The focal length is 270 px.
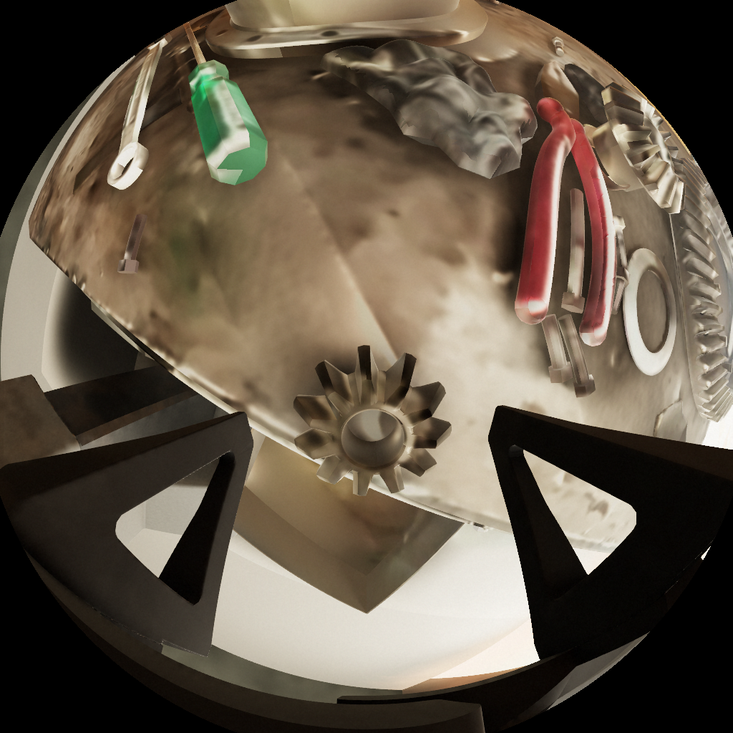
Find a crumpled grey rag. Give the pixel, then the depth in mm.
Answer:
(443, 104), 67 mm

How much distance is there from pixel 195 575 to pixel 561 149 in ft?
0.722

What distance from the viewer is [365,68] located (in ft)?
0.222

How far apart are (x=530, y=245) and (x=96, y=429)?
0.444m

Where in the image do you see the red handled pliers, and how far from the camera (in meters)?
(542, 238), 0.085 meters

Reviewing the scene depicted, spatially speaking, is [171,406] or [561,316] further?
[171,406]

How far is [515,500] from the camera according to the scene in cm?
6.3

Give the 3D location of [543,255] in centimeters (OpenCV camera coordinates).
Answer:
(7.2, -4.5, 8.5)

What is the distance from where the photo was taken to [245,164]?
0.077m

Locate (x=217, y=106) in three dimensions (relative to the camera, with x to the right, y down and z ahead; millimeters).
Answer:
(-64, -112, 63)

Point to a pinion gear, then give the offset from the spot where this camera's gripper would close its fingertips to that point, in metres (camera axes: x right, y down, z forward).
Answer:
(362, 462), offset (-0.003, 0.013, 0.005)

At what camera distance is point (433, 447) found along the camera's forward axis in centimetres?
8.4

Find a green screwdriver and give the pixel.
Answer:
(230, 161)

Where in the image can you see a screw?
(575, 350)

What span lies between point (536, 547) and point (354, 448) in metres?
0.071

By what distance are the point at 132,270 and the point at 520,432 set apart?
177 millimetres

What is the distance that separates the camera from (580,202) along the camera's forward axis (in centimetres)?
8.8

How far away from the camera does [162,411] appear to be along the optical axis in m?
0.350

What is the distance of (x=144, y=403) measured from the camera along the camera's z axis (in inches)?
12.49

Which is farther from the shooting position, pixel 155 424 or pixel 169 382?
pixel 169 382

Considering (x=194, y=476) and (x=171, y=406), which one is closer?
(x=171, y=406)

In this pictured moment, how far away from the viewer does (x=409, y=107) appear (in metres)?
0.073

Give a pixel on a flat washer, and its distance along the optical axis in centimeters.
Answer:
[637,266], 9.6 centimeters
